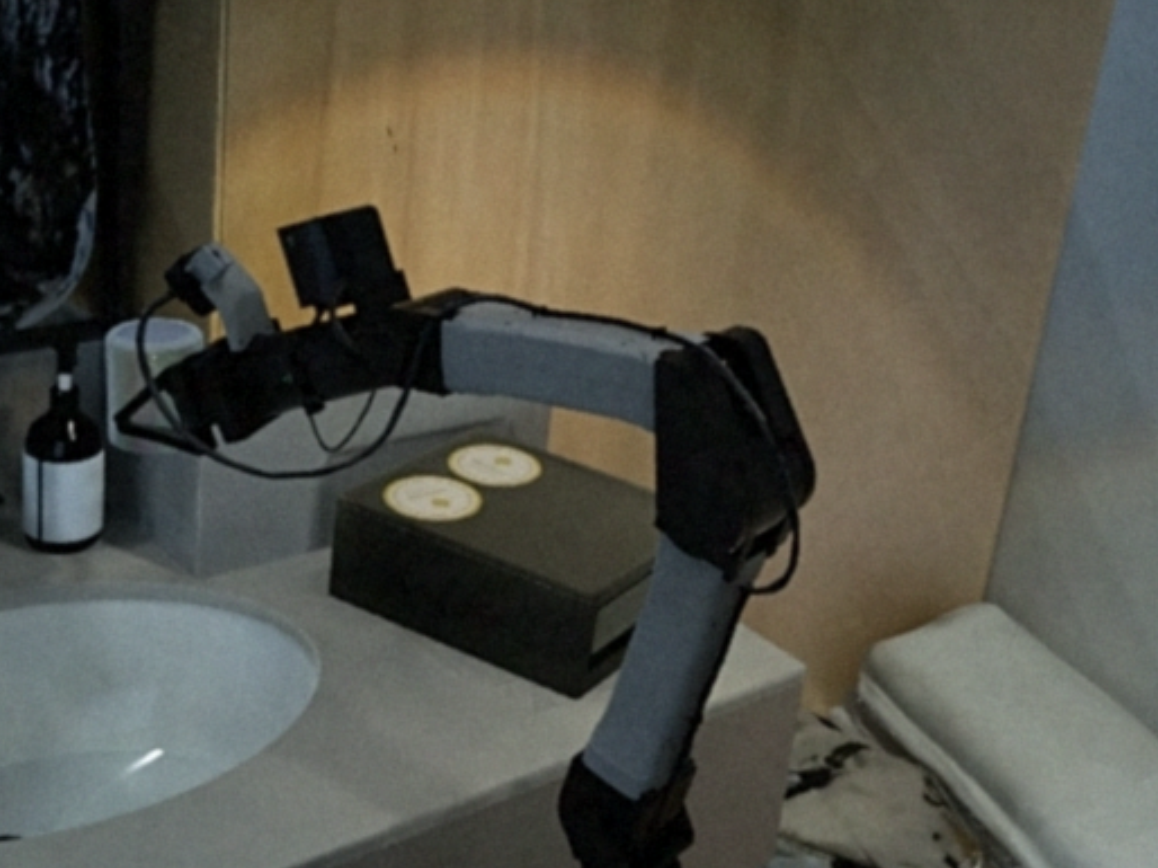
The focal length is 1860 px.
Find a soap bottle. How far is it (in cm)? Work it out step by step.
Position in the image: (68, 463)
Endpoints: (63, 374), (63, 554)
Size in the image = 554 - 374 = 180 px
True size ≈ 15.3 cm
Depth = focal length * true size / size in the image = 1860 * 15.3 / 180 = 158.1 cm
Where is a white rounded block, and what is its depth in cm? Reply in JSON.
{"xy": [1014, 758], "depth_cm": 207.6}
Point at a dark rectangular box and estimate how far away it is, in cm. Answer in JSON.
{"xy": [541, 616], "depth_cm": 143.8}
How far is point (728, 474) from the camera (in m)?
1.102
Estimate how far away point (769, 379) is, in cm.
116.0
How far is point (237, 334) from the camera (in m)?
1.301
